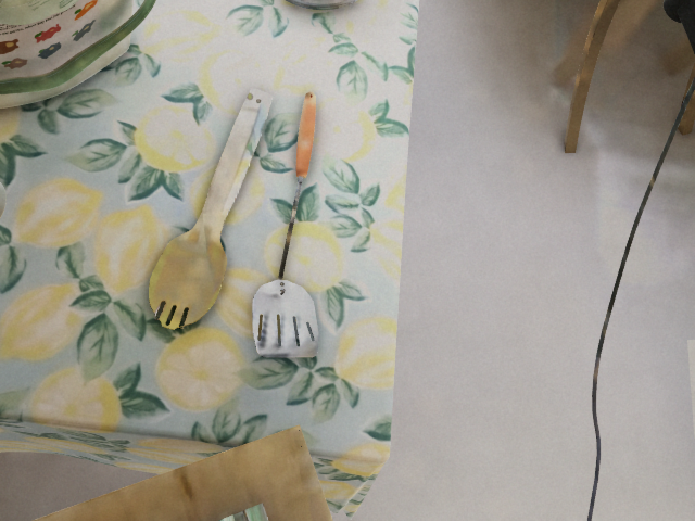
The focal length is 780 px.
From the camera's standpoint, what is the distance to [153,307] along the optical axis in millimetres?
723

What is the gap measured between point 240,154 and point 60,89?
190 mm

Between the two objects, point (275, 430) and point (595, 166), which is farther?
point (595, 166)

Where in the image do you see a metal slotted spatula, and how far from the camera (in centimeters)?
(264, 303), 74.5 centimeters

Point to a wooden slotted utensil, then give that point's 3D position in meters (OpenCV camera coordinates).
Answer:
(186, 261), at (-0.156, 0.001, 0.751)

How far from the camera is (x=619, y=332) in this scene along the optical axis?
65.83 inches

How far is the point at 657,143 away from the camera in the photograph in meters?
1.87

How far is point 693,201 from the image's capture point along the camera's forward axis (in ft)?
6.00

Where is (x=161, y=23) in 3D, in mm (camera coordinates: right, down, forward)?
(-202, -258, 845)

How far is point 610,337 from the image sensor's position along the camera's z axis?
65.54 inches

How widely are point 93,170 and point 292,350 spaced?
0.27 m

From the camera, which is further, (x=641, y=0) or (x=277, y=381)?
(x=641, y=0)

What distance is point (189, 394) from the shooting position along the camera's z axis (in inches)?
28.21

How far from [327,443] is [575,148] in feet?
4.22

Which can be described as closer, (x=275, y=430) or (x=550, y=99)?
(x=275, y=430)

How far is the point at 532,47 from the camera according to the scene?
1.90 meters

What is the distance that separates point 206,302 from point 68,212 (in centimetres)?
16.3

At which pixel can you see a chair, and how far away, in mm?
[598, 27], 1601 mm

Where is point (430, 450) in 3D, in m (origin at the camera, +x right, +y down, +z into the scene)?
(0.161, 0.369, 1.507)

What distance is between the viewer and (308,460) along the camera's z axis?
65.2cm
